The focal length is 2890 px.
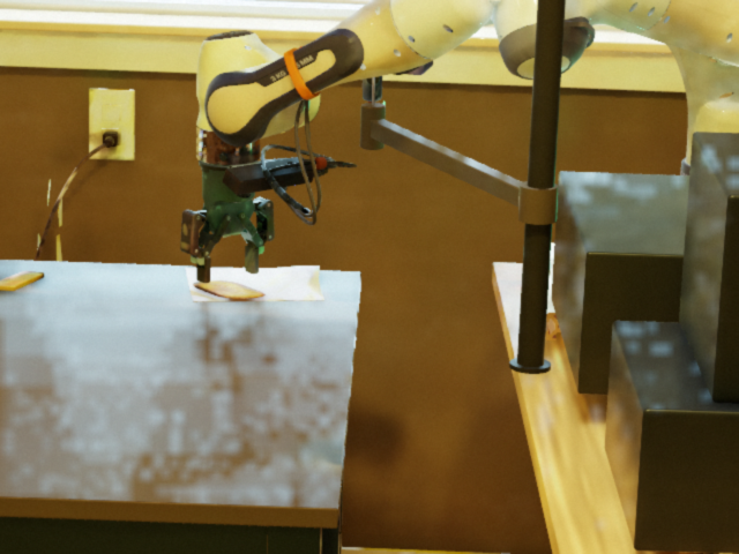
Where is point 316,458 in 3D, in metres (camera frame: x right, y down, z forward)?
(-0.062, 0.213, 3.394)

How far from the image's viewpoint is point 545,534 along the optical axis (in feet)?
15.97

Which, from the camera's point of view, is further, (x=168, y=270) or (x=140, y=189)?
(x=140, y=189)

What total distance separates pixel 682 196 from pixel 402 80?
3.549 feet

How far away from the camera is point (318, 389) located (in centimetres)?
364.4

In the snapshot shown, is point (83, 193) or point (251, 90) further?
point (83, 193)

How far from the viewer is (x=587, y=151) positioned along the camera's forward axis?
468.4 cm

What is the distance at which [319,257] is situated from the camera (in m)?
4.75

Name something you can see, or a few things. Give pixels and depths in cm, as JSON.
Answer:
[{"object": "small rectangular block", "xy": [5, 285], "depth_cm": 402.5}]

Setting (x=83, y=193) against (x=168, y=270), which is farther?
(x=83, y=193)

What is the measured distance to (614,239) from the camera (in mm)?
3429

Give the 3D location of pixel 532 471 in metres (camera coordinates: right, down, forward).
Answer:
(0.273, 0.325, 4.838)

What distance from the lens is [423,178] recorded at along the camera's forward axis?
4709 millimetres

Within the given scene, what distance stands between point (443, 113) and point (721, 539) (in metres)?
1.75

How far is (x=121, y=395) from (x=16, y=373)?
159 millimetres

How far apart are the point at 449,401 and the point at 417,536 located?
0.808ft

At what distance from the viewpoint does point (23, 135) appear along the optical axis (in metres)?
4.72

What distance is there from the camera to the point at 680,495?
302.2 centimetres
